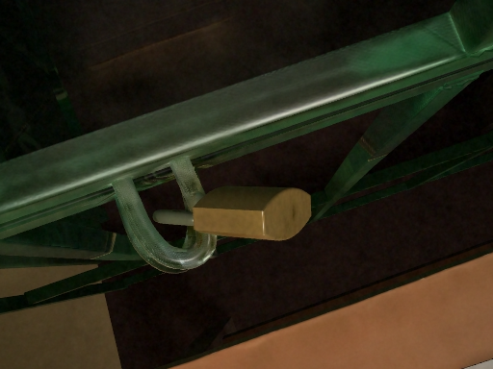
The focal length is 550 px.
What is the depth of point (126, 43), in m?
1.562
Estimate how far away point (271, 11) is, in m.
1.550
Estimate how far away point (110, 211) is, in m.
1.247
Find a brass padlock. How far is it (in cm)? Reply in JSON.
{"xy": [238, 203], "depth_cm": 19.0}
